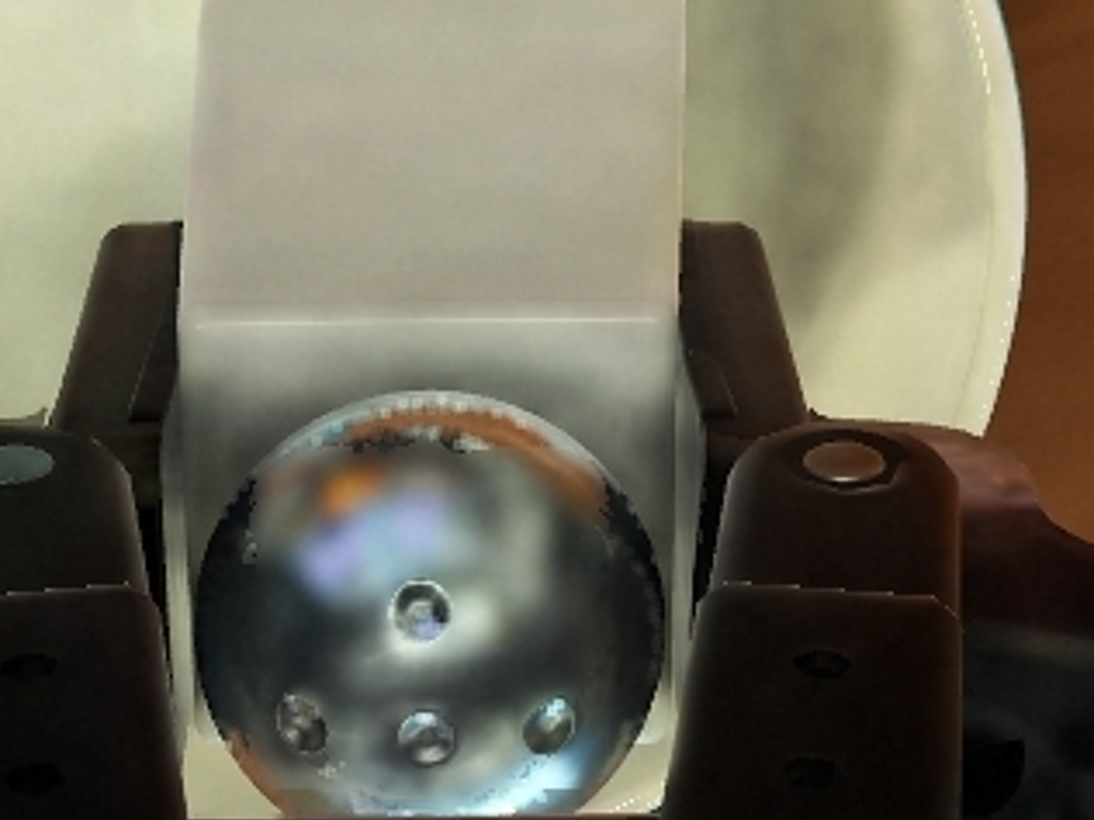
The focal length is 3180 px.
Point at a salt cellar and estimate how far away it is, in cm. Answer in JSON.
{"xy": [451, 586], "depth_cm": 16.3}
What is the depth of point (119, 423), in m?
0.175
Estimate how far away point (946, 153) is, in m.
0.278
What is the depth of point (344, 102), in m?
0.209
